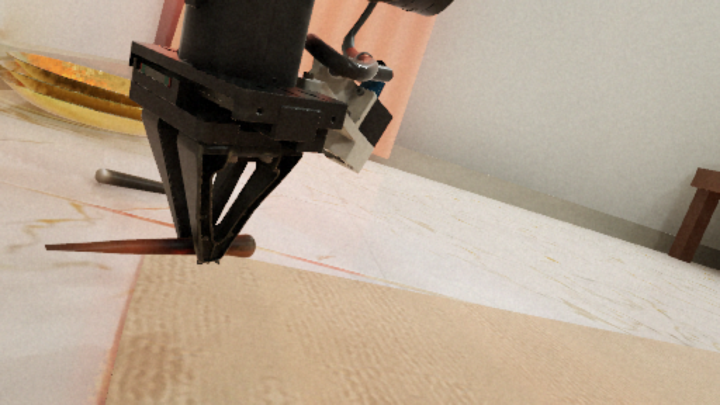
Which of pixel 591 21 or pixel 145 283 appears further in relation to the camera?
pixel 591 21

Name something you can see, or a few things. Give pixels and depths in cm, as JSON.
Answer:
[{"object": "reddish-brown rod", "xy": [144, 245], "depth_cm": 24.3}]

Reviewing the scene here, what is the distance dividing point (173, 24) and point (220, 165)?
5.360 ft

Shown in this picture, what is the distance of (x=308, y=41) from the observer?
250 mm

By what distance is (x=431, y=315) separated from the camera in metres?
0.426

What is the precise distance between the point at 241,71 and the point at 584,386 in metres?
0.344

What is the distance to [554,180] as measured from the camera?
1.990m

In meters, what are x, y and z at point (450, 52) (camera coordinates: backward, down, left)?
(-1.815, -0.547, -0.332)

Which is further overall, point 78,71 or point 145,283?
point 78,71

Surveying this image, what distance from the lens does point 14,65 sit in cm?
80.6

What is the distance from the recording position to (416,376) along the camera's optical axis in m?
0.311

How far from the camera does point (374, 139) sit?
12.59 inches

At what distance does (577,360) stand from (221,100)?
0.381 m

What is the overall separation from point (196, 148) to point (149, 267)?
15.8 cm

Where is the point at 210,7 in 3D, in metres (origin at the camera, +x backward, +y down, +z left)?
(-0.212, -0.083, 0.064)

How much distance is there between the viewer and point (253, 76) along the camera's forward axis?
0.725 ft

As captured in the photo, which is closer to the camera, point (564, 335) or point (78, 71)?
point (564, 335)

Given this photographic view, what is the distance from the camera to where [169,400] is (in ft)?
0.708
